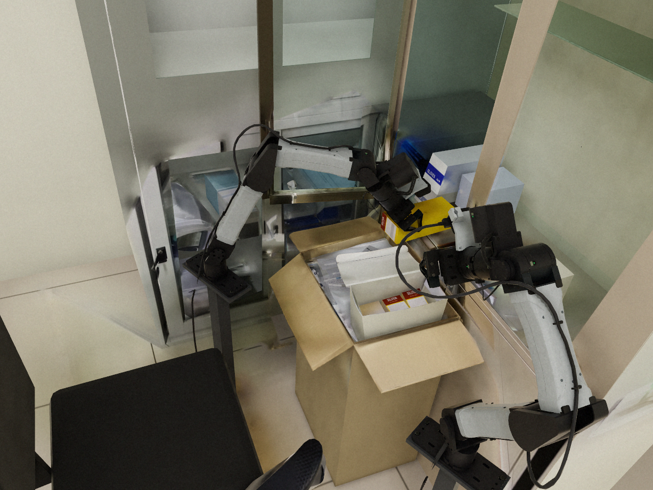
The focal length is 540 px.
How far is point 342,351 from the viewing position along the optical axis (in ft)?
4.14

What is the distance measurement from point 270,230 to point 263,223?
0.153 ft

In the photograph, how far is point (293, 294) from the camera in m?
1.45

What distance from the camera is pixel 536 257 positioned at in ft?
2.58

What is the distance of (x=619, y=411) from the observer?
3.473 ft

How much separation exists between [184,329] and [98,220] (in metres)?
0.65

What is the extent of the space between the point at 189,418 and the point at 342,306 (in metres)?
0.47

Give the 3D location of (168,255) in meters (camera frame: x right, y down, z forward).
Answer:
(-0.537, 0.034, 1.831)

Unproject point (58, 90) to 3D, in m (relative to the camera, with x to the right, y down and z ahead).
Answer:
(-0.960, -0.551, 1.925)

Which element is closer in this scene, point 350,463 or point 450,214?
point 450,214

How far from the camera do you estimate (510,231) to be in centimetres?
84.2

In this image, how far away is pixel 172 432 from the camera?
1298 mm

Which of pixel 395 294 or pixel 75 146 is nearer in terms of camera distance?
pixel 395 294

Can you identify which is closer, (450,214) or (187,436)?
(450,214)

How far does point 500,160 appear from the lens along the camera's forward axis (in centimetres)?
108.5

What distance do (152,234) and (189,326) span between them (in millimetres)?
476

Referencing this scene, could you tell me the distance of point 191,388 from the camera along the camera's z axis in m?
1.40
